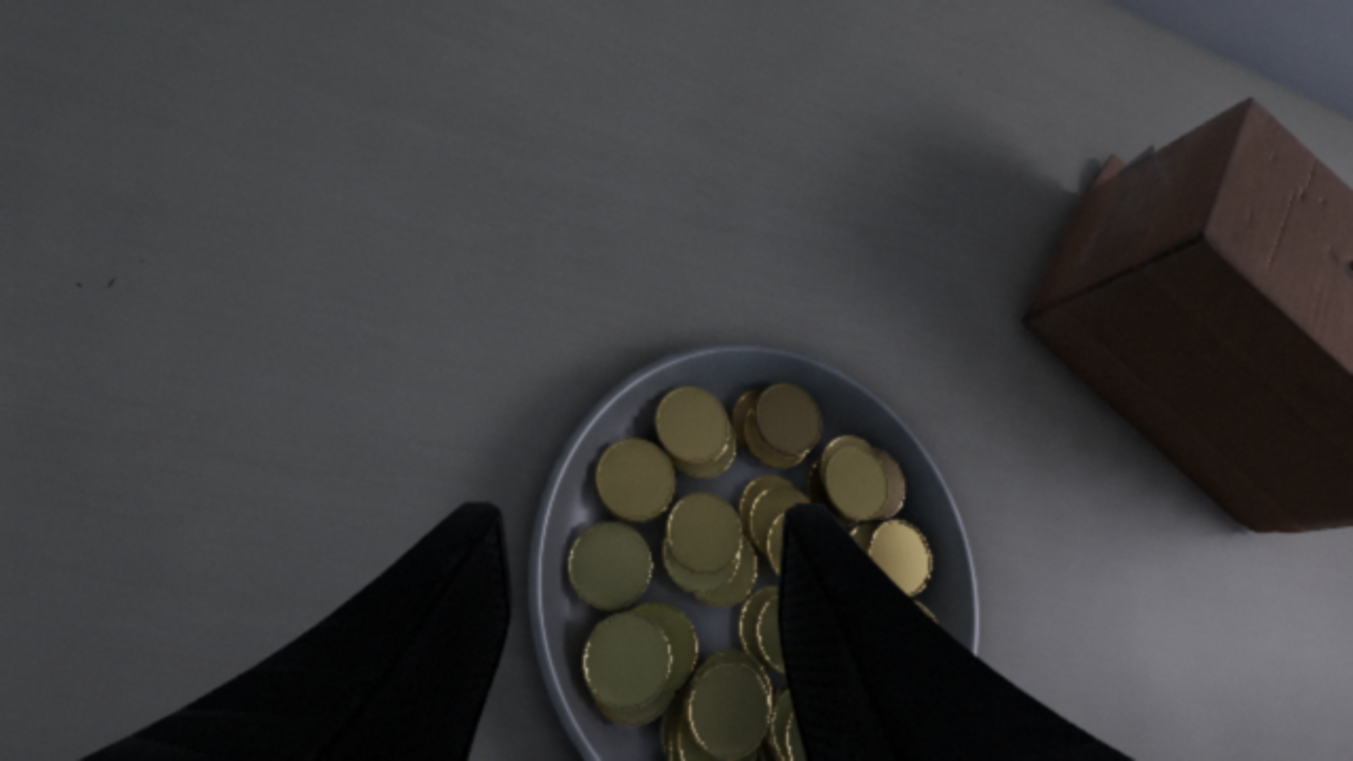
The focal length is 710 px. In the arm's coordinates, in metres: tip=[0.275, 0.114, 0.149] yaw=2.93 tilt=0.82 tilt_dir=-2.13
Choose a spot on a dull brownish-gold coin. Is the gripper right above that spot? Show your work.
Dull brownish-gold coin: pixel (776, 415)
Spot straight below the gripper: (501, 600)
Offset right in the picture ≈ 0.113 m
Offset up in the picture ≈ 0.082 m
Picture right, in the arm's axes = (cos(yaw), sin(yaw)) = (cos(2.93), sin(2.93)) = (-0.978, 0.210)
Picture up, in the arm's axes = (-sin(yaw), cos(yaw)) = (-0.210, -0.978)
Move = offset right * picture right + offset up * picture up = 0.113 * (-0.978, 0.210) + 0.082 * (-0.210, -0.978) = (-0.128, -0.056) m
New position = tip + move = (0.275, 0.114) + (-0.128, -0.056) = (0.147, 0.058) m
Length of the move = sqrt((-0.128)^2 + (-0.056)^2) = 0.140 m
Lined up (within 0.02 m)? 0.140 >= 0.02, so no
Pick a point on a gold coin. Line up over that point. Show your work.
Gold coin: pixel (690, 417)
Spot straight below the gripper: (501, 600)
Offset right in the picture ≈ 0.072 m
Offset up in the picture ≈ 0.076 m
Picture right, in the arm's axes = (cos(yaw), sin(yaw)) = (cos(2.93), sin(2.93)) = (-0.978, 0.210)
Picture up, in the arm's axes = (-sin(yaw), cos(yaw)) = (-0.210, -0.978)
Move = offset right * picture right + offset up * picture up = 0.072 * (-0.978, 0.210) + 0.076 * (-0.210, -0.978) = (-0.086, -0.059) m
New position = tip + move = (0.275, 0.114) + (-0.086, -0.059) = (0.189, 0.055) m
Length of the move = sqrt((-0.086)^2 + (-0.059)^2) = 0.104 m
Lined up before moving (within 0.02 m)? 0.104 >= 0.02, so no
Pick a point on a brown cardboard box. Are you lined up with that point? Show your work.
Brown cardboard box: pixel (1231, 267)
Spot straight below the gripper: (501, 600)
Offset right in the picture ≈ 0.297 m
Offset up in the picture ≈ 0.145 m
Picture right, in the arm's axes = (cos(yaw), sin(yaw)) = (cos(2.93), sin(2.93)) = (-0.978, 0.210)
Picture up, in the arm's axes = (-sin(yaw), cos(yaw)) = (-0.210, -0.978)
Move = offset right * picture right + offset up * picture up = 0.297 * (-0.978, 0.210) + 0.145 * (-0.210, -0.978) = (-0.321, -0.079) m
New position = tip + move = (0.275, 0.114) + (-0.321, -0.079) = (-0.046, 0.035) m
Length of the move = sqrt((-0.321)^2 + (-0.079)^2) = 0.331 m
Lined up (within 0.02 m)? 0.331 >= 0.02, so no
